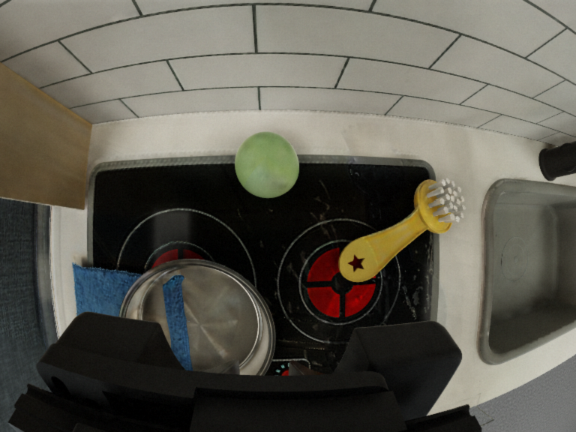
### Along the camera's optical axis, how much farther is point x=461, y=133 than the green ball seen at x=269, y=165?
about 0.058 metres

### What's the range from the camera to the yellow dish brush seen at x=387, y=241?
about 0.191 metres

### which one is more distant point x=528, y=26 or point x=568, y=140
point x=568, y=140

